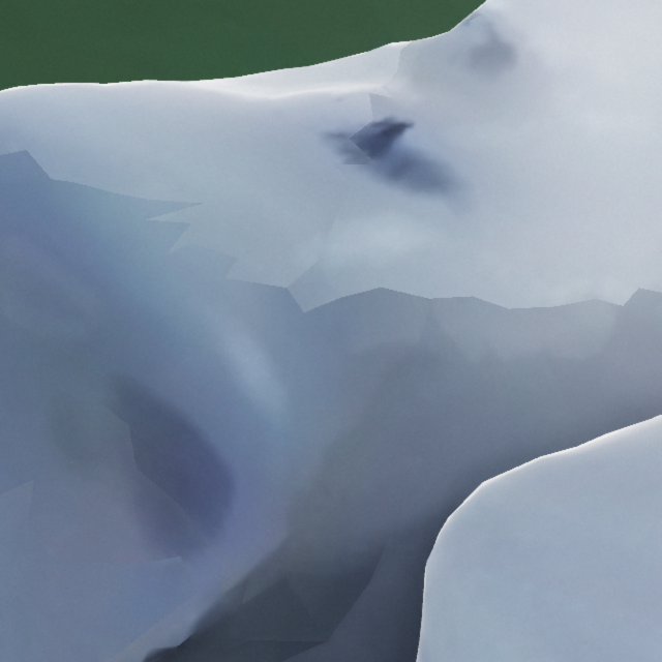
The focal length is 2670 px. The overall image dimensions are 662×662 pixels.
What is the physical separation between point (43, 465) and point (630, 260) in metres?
0.172

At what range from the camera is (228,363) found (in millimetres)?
718

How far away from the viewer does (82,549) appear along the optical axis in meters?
0.738

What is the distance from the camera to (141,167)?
727 mm

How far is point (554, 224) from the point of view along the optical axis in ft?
2.360

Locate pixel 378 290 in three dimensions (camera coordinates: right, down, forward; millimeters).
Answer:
(12, -11, 707)

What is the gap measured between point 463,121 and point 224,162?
7.0cm

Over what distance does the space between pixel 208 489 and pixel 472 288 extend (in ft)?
0.299

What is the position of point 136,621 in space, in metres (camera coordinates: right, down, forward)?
(-0.053, 0.079, 0.729)

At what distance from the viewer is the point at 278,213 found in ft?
2.359

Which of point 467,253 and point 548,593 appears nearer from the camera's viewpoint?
point 548,593

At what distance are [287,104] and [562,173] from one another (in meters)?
0.079

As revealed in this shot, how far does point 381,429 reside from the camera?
2.325 ft

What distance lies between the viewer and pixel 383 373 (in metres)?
0.706

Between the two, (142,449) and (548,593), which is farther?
(142,449)

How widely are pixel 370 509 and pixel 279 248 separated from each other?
0.074m

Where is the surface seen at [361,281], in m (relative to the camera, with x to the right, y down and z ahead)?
(0.008, -0.013, 0.708)

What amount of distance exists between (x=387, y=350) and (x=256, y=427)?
0.042m

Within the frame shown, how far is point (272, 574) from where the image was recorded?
72.2 cm

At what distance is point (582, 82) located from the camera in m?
0.758

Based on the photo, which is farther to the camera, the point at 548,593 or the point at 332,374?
the point at 332,374
